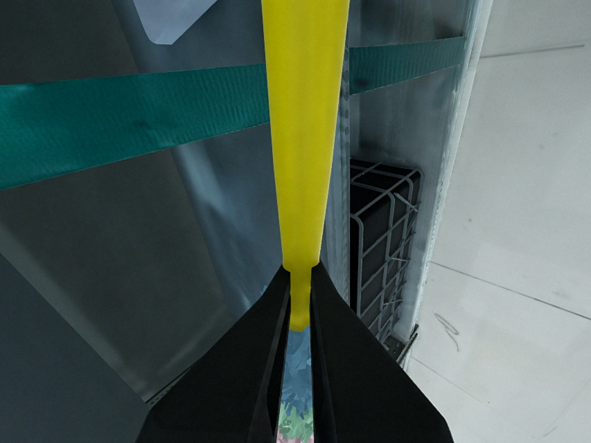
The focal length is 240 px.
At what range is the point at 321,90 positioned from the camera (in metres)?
0.055

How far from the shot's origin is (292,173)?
0.068 meters

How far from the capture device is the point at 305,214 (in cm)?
7.7

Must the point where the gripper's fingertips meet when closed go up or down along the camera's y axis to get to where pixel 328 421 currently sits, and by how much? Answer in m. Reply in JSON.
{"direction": "down", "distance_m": 0.020}

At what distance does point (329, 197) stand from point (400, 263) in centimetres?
53.0

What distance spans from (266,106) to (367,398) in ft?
0.747

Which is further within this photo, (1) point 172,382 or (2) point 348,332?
(1) point 172,382

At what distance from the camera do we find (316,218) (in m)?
0.079

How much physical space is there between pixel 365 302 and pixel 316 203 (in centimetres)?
64.8

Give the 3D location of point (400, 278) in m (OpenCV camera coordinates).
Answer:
(0.345, 0.186, 0.786)

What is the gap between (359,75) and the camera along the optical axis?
0.279 metres

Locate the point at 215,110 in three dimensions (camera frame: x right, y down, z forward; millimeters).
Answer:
(-62, -87, 191)

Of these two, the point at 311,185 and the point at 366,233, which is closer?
the point at 311,185

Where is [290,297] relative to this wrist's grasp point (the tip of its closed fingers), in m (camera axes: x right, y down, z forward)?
(-0.005, 0.013, -0.010)

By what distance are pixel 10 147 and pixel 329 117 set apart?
6.61 inches

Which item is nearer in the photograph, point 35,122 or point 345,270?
point 35,122

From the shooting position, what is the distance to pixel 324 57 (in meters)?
0.051

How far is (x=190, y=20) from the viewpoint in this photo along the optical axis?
33.8cm

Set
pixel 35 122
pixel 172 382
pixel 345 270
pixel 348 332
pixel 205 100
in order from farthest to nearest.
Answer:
1. pixel 172 382
2. pixel 345 270
3. pixel 205 100
4. pixel 35 122
5. pixel 348 332

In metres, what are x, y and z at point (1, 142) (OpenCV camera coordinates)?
(-0.146, -0.039, 0.125)

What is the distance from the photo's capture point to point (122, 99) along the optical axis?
15.2 centimetres

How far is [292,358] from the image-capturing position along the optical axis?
0.111 metres

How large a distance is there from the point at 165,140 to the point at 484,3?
26.51 inches

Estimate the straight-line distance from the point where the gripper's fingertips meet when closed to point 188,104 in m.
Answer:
0.146

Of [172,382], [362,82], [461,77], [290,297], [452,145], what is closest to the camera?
[290,297]

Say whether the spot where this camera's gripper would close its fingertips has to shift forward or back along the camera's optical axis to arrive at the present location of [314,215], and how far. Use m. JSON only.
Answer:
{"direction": "back", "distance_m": 0.038}

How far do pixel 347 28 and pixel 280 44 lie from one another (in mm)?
254
